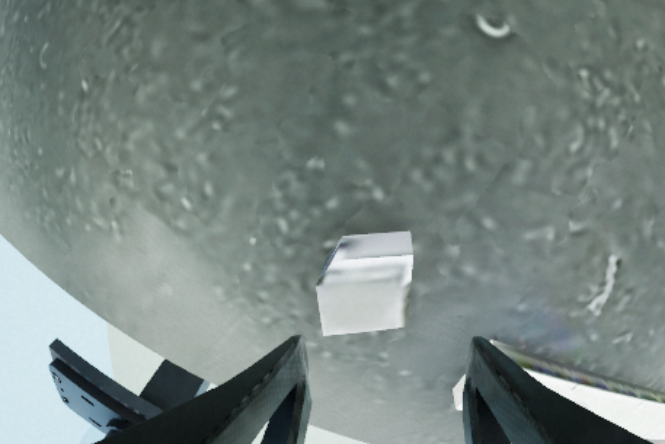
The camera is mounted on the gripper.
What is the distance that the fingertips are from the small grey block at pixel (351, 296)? Estimated at 0.027 m.
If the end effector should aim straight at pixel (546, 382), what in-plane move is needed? 0.081 m right and 0.051 m down.
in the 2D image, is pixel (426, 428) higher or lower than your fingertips In the 2D image, pixel (426, 428) appears lower than the fingertips.
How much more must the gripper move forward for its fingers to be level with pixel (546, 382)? 0.030 m.
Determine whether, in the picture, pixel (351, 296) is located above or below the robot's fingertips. Pixel (351, 296) appears above the robot's fingertips in the picture.
